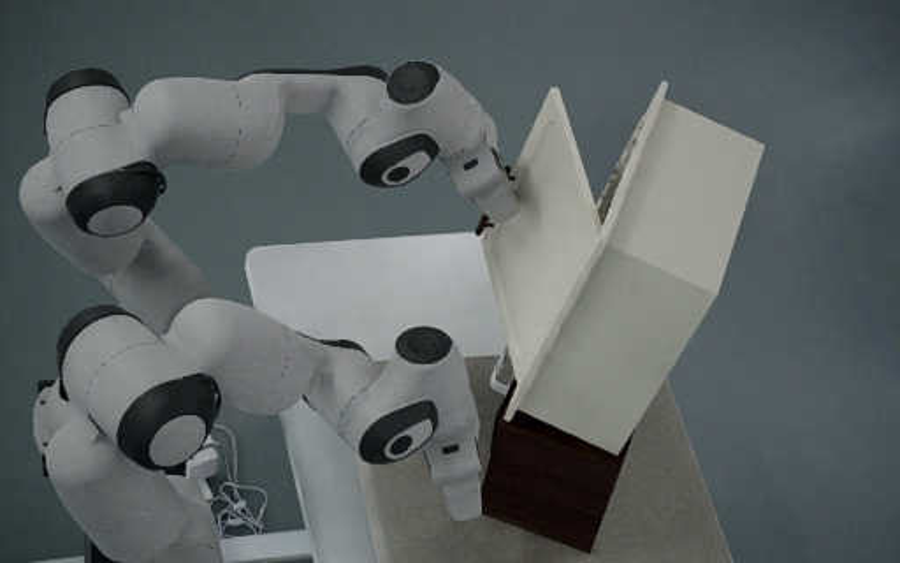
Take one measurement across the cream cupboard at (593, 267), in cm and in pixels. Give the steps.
Real size ≈ 47.1 cm
Edges: (526, 413), (671, 102)
Size in the image = √((671 - 526)² + (413 - 102)²) = 343 px
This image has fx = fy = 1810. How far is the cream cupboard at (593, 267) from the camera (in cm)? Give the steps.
Distance = focal length × real size / size in the image = 1810 × 47.1 / 343 = 248.5 cm
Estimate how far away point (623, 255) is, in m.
2.267
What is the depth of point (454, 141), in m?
2.403
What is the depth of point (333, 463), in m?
2.767
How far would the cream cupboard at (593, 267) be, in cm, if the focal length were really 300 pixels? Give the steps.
Distance = focal length × real size / size in the image = 300 × 47.1 / 343 = 41.2 cm
